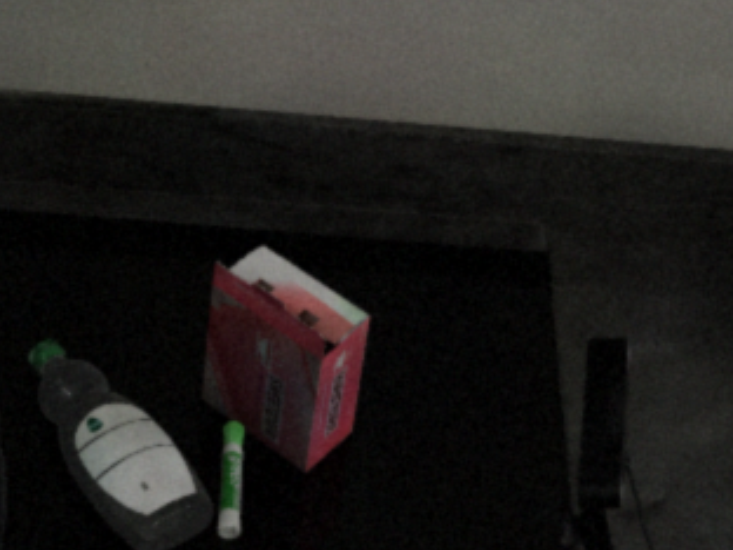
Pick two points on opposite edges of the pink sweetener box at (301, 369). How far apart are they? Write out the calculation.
Real span ~ 15.5 cm
Edges: (209, 308), (354, 405)
Apparent span = sqrt((354 - 209)**2 + (405 - 308)**2) = 174 px
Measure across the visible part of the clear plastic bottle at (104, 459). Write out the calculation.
Real span ~ 8.3 cm
Edges: (76, 481), (154, 423)
Apparent span = sqrt((154 - 76)**2 + (481 - 423)**2) = 97 px
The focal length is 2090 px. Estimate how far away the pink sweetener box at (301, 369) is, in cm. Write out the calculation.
Depth = focal length * real span / apparent span = 2090 * 15.5 / 174 = 186.2 cm
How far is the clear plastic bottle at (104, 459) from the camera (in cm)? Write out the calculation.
Depth = focal length * real span / apparent span = 2090 * 8.3 / 97 = 178.8 cm
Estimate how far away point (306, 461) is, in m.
1.83
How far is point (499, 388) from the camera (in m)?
1.94
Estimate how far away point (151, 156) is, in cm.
200.8
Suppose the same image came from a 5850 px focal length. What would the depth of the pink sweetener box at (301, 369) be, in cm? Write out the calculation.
Depth = focal length * real span / apparent span = 5850 * 15.5 / 174 = 521.1 cm
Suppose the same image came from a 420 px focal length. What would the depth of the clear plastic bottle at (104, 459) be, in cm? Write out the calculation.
Depth = focal length * real span / apparent span = 420 * 8.3 / 97 = 35.9 cm
